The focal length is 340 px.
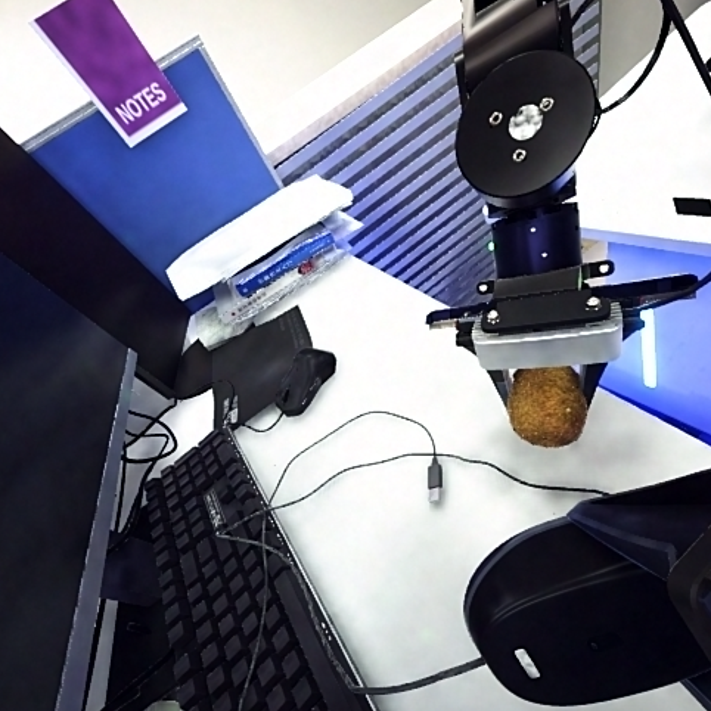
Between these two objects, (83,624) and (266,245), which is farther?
(266,245)

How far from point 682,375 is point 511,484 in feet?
2.189

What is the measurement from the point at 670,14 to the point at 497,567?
0.310 meters

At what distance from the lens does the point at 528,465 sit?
30.6 cm

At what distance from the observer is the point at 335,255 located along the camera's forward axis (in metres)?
0.723

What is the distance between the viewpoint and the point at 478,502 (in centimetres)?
30.4

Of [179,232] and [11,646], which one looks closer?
[11,646]

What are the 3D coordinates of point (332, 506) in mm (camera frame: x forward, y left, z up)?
(363, 25, -164)

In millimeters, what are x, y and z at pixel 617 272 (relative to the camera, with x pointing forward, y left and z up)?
(652, -506, 161)

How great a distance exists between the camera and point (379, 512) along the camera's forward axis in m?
0.337

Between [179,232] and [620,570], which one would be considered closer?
[620,570]

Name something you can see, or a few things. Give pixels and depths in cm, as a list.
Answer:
- booklets [261,306]: 70.7 cm
- thin dark grey cable [435,490]: 31.7 cm
- black keyboard [229,596]: 30.7 cm
- black mouse [322,363]: 48.9 cm
- kiwi [562,415]: 23.8 cm

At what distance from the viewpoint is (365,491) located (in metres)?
0.358

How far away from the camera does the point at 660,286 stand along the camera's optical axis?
0.709 feet

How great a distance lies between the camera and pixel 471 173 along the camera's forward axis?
0.178 meters

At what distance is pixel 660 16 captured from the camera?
117.2 centimetres

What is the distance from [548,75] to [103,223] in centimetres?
86.6

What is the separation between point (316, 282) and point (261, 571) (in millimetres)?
543
